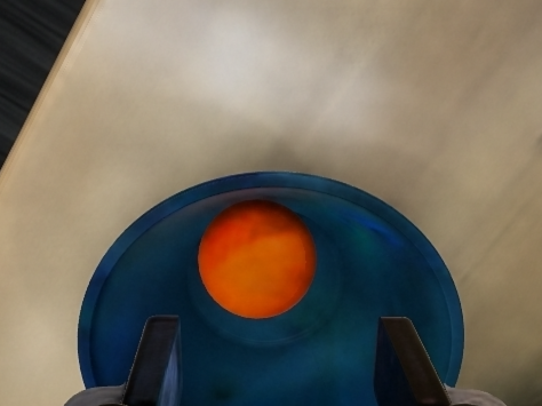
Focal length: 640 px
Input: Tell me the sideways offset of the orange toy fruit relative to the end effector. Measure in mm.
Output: Left: 4 mm
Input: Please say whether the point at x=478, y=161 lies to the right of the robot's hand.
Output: Yes
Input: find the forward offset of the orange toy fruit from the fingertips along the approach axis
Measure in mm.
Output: 37 mm
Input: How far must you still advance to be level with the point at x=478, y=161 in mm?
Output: 89 mm
